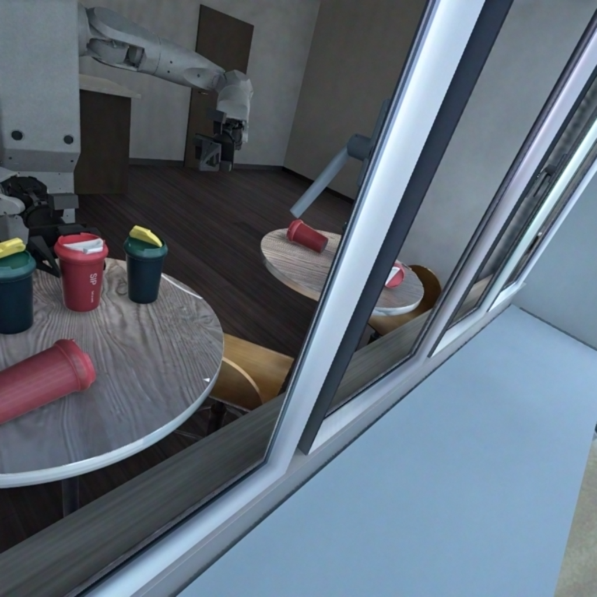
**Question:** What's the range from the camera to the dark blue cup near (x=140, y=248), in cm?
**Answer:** About 77 centimetres.

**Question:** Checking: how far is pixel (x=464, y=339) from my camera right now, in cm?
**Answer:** The depth is 146 centimetres.

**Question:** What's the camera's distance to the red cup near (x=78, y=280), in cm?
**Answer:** Its depth is about 70 centimetres.

